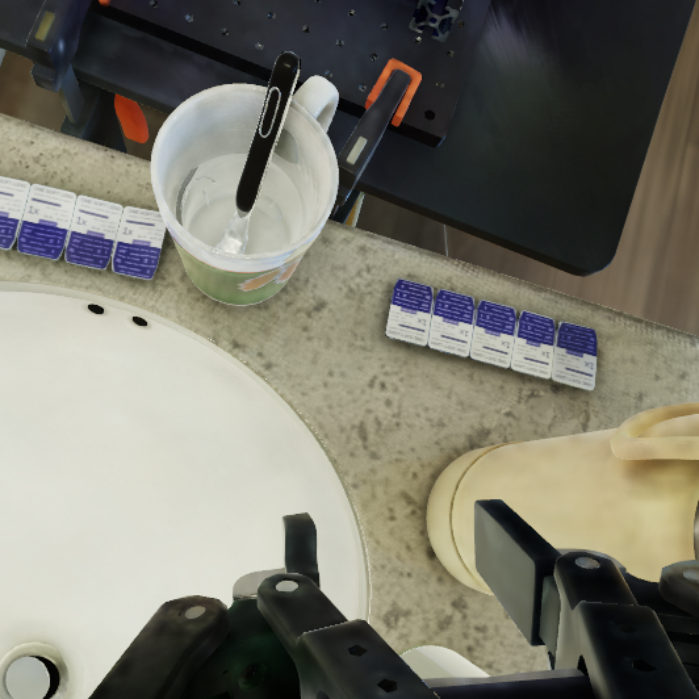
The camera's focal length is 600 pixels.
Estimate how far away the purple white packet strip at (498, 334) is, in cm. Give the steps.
Actual size ~ 14.7 cm
Edges: (390, 306), (596, 360)
Apparent size = sqrt((596 - 390)**2 + (360 - 306)**2) = 213 px
Depth = focal length * actual size / apparent size = 600 * 14.7 / 213 = 41.4 cm
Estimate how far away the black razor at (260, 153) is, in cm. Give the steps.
Actual size ~ 8.3 cm
Edges: (243, 211), (291, 52)
Apparent size = sqrt((291 - 243)**2 + (211 - 52)**2) = 166 px
Depth = focal length * actual size / apparent size = 600 * 8.3 / 166 = 30.0 cm
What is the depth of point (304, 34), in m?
0.416
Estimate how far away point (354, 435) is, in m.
0.394
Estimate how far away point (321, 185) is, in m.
0.318
